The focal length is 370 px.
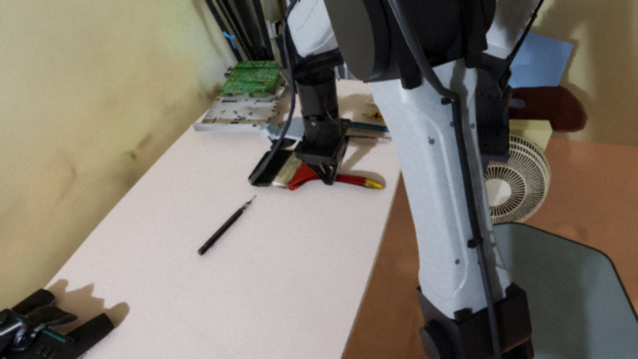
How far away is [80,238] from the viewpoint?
0.673 meters

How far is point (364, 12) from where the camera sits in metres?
0.220

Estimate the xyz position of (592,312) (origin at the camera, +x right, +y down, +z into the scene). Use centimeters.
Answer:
(47.9, 23.3, 64.2)

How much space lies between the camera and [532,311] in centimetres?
65.6

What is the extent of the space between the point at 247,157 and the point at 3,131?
37.6 cm

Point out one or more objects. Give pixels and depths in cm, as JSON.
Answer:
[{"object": "metal tweezers", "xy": [364, 140], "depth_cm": 72.1}, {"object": "green circuit board", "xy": [258, 84], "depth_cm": 83.6}, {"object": "black rail", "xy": [233, 49], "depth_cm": 93.4}, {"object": "black precision screwdriver", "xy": [205, 247], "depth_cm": 57.3}]

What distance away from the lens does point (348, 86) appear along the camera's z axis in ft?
2.889

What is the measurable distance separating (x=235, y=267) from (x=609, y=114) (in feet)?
5.092

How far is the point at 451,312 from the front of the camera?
29.1 cm

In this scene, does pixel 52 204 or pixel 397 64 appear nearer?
pixel 397 64

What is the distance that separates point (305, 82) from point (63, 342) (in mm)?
452

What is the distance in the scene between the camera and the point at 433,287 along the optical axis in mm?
306

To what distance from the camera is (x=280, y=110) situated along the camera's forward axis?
2.770 ft

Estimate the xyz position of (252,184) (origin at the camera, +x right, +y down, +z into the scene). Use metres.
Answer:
(-0.119, 0.008, 0.659)

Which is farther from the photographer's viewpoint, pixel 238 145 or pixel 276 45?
pixel 238 145

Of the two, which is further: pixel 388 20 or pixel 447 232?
pixel 447 232

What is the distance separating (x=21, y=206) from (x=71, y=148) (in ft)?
0.393

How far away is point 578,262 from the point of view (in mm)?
712
